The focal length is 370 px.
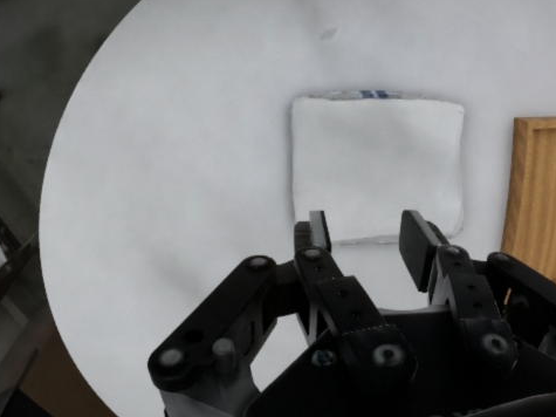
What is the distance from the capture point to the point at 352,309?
8.7cm

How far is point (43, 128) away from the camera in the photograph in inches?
38.81

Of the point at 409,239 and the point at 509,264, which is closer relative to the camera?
the point at 509,264

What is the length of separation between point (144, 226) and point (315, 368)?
0.30m

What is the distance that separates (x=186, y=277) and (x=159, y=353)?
30.1 centimetres

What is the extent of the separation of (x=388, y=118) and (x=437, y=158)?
0.210 feet

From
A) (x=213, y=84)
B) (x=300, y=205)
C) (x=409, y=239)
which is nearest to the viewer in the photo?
(x=409, y=239)

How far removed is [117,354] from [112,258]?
0.14 meters

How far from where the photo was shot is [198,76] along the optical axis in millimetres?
299

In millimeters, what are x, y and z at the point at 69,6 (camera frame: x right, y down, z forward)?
(-624, -602, 859)

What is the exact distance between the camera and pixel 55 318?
0.38 metres

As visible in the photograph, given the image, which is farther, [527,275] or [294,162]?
[294,162]

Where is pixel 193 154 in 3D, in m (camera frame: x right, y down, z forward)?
(-0.076, -0.049, 0.324)

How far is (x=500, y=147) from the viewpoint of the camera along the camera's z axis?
1.135 feet

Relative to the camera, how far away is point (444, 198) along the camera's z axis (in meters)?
0.33

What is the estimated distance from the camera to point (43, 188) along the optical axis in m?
0.32

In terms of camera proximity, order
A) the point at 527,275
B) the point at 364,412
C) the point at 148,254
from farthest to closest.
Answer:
the point at 148,254, the point at 527,275, the point at 364,412

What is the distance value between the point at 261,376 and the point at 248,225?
0.21 metres

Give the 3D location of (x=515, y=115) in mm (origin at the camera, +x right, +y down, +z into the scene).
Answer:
(259, -102, 334)

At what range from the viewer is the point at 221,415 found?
7.2 centimetres

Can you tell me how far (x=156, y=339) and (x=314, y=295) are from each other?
0.36 metres

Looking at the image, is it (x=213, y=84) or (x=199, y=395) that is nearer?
(x=199, y=395)

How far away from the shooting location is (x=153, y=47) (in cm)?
28.5
